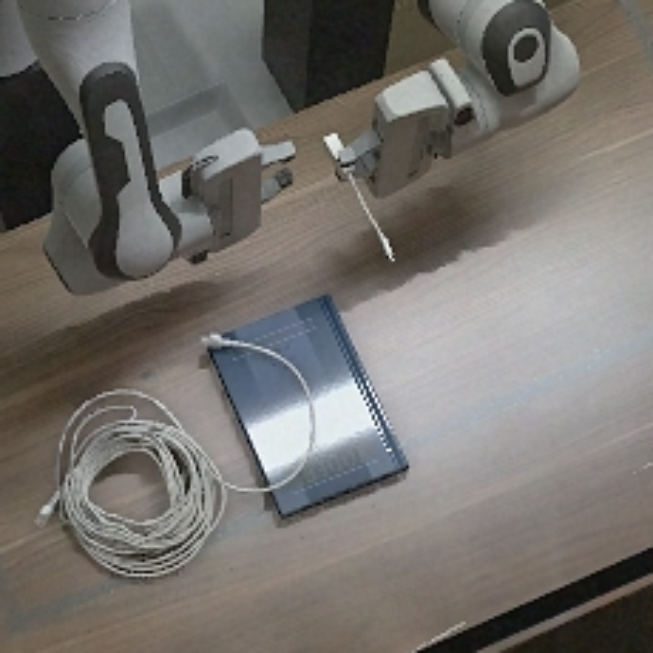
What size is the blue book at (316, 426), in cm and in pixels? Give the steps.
Actual span ≈ 24.2 cm
Edge pixels: (268, 315), (345, 493)
Span in pixels = √((345 − 268)² + (493 − 315)²) = 194 px
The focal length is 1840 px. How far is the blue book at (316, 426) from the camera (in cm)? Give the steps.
Distance from the camera = focal length × actual span ÷ span in pixels = 1840 × 24.2 ÷ 194 = 229.5 cm
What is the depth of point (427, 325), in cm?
224.7
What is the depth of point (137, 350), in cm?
224.8
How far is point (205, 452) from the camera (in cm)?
220.4
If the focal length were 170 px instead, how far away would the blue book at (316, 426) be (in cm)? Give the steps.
Distance from the camera = focal length × actual span ÷ span in pixels = 170 × 24.2 ÷ 194 = 21.2 cm
